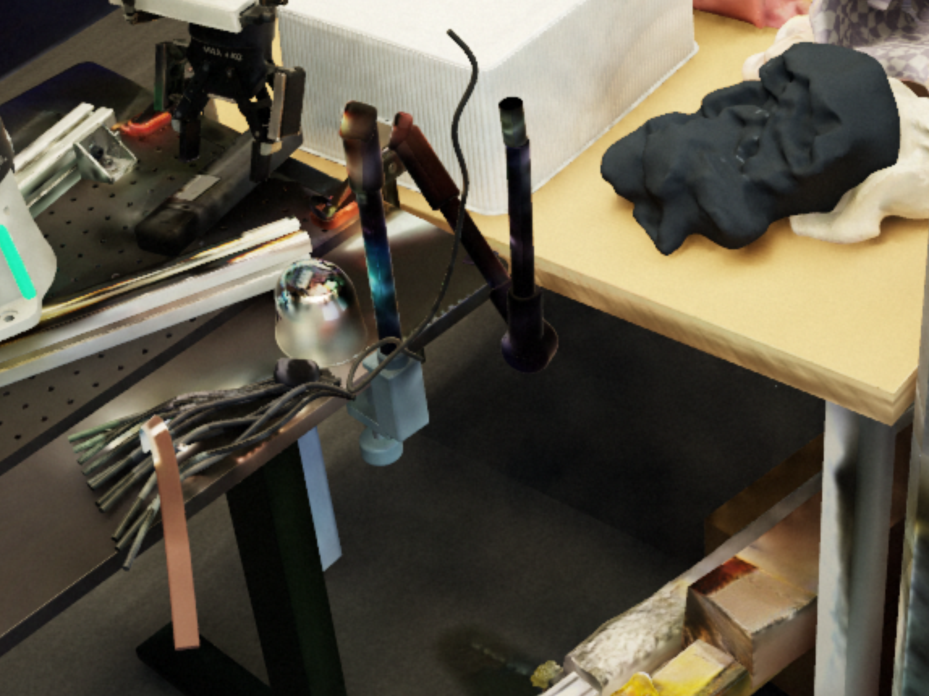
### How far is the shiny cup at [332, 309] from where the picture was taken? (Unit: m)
1.40

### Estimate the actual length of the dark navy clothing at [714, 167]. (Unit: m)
0.26

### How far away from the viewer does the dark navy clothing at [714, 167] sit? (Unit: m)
1.63

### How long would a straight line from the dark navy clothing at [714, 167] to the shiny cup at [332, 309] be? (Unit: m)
0.43

